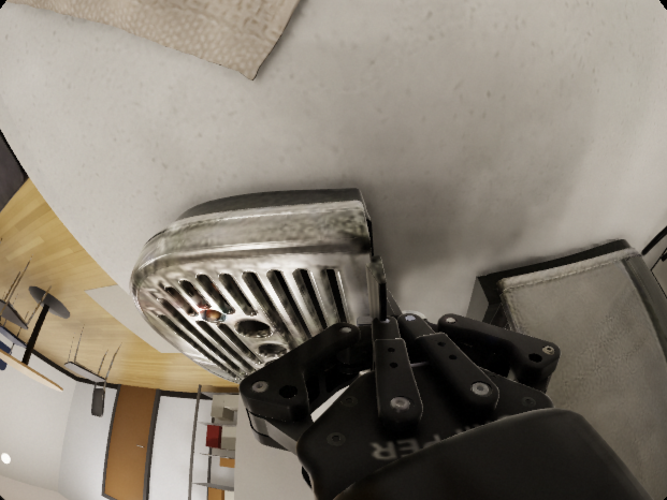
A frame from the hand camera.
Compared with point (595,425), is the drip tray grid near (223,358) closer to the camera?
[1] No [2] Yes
1
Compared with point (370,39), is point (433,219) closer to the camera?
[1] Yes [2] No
2
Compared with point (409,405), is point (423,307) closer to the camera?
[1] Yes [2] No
2
